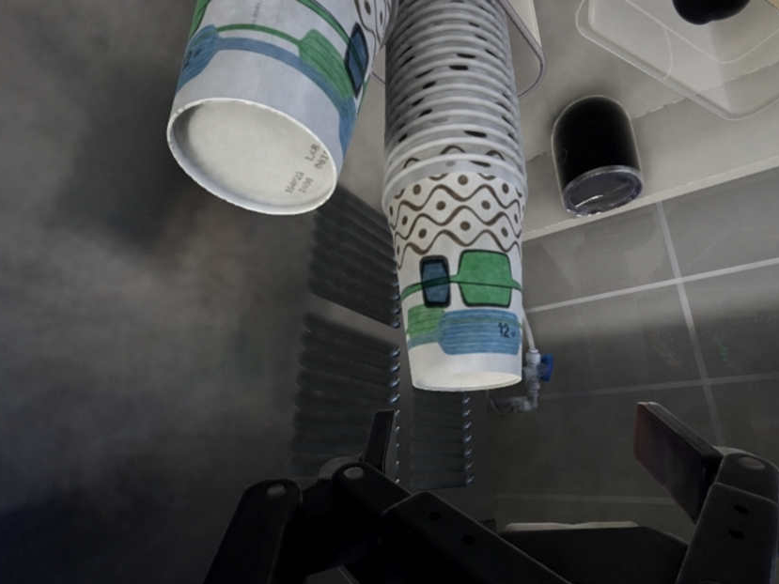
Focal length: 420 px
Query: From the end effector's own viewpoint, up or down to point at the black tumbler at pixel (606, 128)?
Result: up
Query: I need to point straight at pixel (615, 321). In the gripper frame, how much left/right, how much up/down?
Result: 18.0 cm to the right and 3.2 cm down
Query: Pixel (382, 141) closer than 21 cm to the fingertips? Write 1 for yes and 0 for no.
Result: 0
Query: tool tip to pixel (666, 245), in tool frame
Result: 23.4 cm to the right, 5.0 cm up and 29.7 cm forward
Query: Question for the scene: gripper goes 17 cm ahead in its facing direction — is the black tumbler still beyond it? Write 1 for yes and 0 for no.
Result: 1
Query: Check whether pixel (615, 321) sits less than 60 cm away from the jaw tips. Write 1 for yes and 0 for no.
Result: 1
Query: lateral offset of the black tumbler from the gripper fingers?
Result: 16.0 cm to the right
